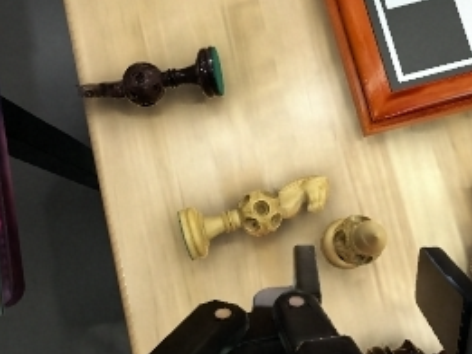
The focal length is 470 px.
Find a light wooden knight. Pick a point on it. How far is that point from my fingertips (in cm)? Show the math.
Where the fingertips would meet: at (365, 268), depth ≈ 16.4 cm
Light wooden knight: at (268, 215), depth ≈ 25.6 cm
Ahead = object depth − fingertip depth = 25.6 − 16.4 = 9.2 cm
Right of the fingertips ≈ -3.3 cm
Down from the fingertips ≈ -1.4 cm
Total distance = √(ahead² + right² + down²) = √(9.2² + (-3.3)² + (-1.4)²) = 9.9 cm
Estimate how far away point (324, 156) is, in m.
0.285
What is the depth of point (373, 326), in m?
0.269
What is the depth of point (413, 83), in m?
0.268
